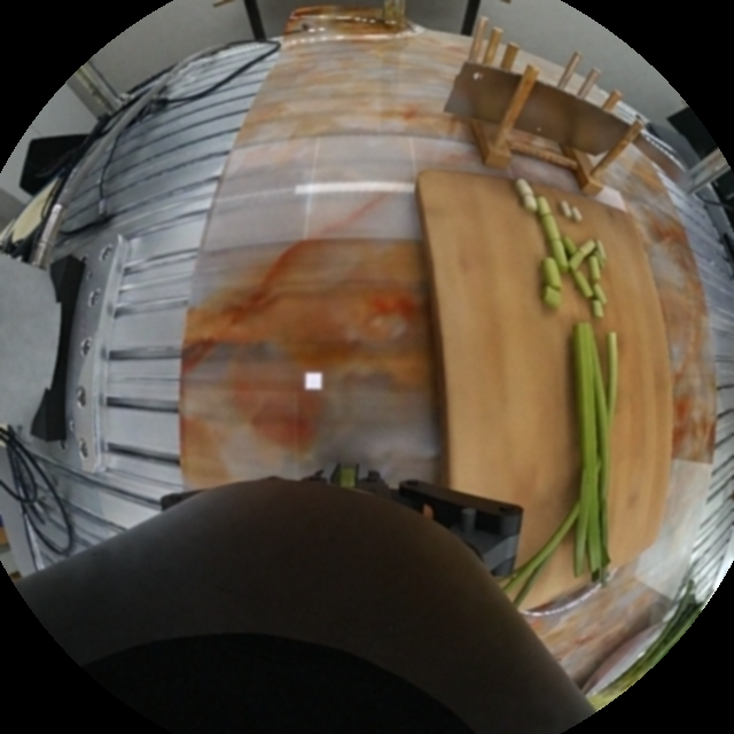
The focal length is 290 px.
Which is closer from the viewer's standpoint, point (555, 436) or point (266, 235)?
point (555, 436)

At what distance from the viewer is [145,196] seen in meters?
0.20

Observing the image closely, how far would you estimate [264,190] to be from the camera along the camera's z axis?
0.626ft

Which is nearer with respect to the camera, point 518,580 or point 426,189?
point 518,580

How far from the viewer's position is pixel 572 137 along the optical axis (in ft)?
0.53

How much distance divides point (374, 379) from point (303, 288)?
2.98 inches

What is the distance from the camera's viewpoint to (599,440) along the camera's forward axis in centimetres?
13.3

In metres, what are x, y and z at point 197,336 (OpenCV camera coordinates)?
(-0.120, -0.022, 0.178)

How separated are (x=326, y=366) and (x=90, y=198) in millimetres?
409

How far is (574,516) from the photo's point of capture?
124 millimetres

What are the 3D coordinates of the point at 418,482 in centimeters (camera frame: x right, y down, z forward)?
(2.2, 5.1, 11.7)

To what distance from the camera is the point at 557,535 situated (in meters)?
0.12

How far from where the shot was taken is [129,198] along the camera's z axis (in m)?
0.20

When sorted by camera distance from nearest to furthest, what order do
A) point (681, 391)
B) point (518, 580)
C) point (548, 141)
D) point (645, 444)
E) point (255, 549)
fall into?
point (255, 549) → point (518, 580) → point (645, 444) → point (681, 391) → point (548, 141)

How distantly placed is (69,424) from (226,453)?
17.9cm

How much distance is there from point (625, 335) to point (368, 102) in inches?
12.68

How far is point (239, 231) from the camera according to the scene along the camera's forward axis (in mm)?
187
